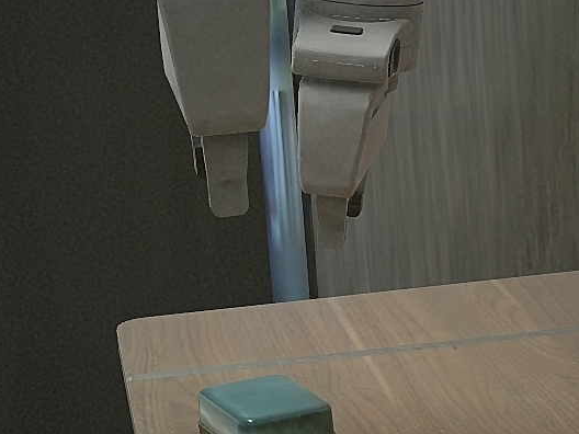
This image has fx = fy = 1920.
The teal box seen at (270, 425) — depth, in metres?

Around 1.47 m.

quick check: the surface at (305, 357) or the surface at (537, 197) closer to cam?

Going with the surface at (305, 357).

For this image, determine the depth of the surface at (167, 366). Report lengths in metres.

1.79 m.

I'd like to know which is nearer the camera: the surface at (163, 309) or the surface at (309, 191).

The surface at (309, 191), by the look of it.

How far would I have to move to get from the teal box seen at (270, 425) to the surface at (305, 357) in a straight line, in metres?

About 0.31 m, straight-line.

